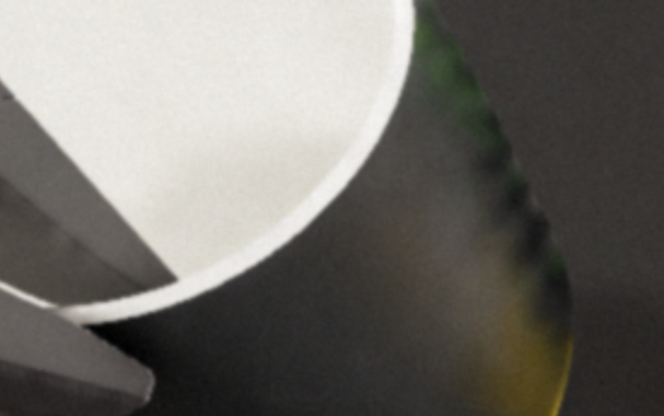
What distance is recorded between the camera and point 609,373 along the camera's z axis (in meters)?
0.428

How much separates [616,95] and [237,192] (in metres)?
0.124

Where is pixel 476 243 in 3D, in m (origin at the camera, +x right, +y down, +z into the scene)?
(0.021, 0.005, 0.291)

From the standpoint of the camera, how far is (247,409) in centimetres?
27.7

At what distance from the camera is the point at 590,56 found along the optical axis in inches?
18.57

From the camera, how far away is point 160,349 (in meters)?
0.266

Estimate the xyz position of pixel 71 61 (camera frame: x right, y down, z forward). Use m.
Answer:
(-0.043, -0.024, 0.337)

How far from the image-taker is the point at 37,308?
255 millimetres

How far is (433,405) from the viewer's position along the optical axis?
295 millimetres

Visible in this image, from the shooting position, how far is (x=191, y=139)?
0.364 meters

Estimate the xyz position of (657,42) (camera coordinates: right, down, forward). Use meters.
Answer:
(0.075, -0.038, 0.468)

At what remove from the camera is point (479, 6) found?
48.9 centimetres

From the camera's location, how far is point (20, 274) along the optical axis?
0.273 m
